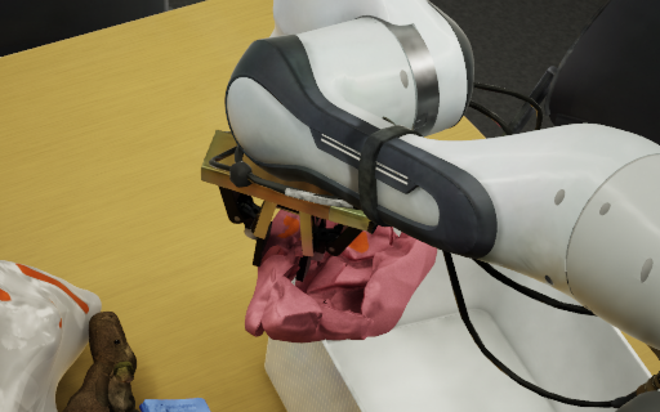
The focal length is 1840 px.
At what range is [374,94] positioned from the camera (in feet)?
4.158

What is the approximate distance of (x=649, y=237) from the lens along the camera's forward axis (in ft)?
3.517

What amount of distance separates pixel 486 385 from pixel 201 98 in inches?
20.32

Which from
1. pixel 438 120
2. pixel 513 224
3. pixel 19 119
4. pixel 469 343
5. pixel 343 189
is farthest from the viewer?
pixel 19 119

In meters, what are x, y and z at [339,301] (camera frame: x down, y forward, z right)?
(0.082, 1.574, 0.008)

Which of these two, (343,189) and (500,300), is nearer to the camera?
(343,189)

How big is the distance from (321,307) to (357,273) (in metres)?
0.052

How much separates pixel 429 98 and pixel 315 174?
0.112 metres

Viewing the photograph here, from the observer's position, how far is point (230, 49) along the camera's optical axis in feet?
7.370

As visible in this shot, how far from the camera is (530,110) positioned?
232.4 centimetres

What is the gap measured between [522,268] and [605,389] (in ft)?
2.235

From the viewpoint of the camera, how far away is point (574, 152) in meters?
1.132

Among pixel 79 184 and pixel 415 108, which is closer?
pixel 415 108

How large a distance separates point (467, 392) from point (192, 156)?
0.436 metres

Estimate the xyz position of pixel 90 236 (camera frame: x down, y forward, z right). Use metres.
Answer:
(0.033, 1.975, -0.257)

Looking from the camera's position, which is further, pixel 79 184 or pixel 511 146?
pixel 79 184

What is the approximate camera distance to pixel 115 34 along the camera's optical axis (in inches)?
87.83

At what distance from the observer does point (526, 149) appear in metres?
1.146

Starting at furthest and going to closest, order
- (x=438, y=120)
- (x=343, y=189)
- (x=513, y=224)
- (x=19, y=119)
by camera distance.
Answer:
(x=19, y=119), (x=438, y=120), (x=343, y=189), (x=513, y=224)

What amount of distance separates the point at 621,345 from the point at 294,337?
39.1cm

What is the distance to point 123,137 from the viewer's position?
2.099 meters

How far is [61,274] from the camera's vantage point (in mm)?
1927

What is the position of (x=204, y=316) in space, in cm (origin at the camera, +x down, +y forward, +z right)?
(11.5, 191.8, -13.1)
